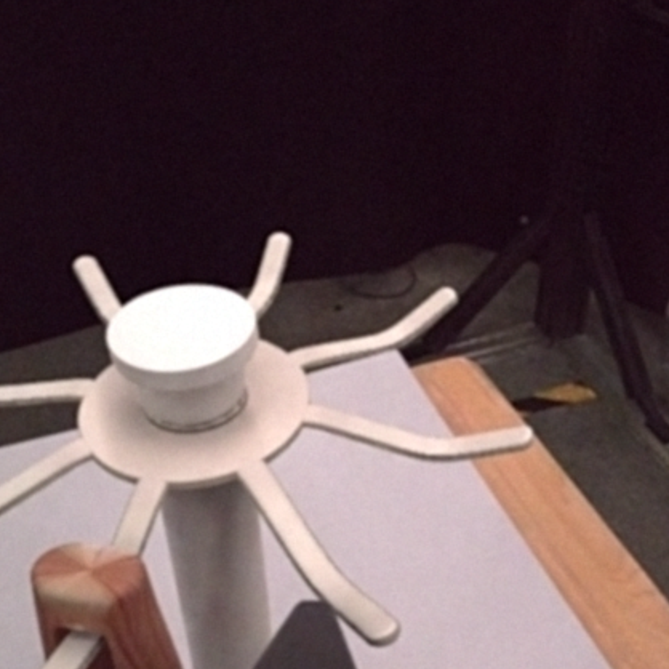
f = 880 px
[request] depth from camera for the point at (431, 600)
Round it.
[reply] approximately 0.6 m
[request] Report the depth value at the point at (40, 263). Round it.
[reply] approximately 1.8 m
[request] In terms of depth, which comes first from the camera: the white hook stand seen at (140, 420) or the point at (95, 87)?
[reply] the white hook stand seen at (140, 420)
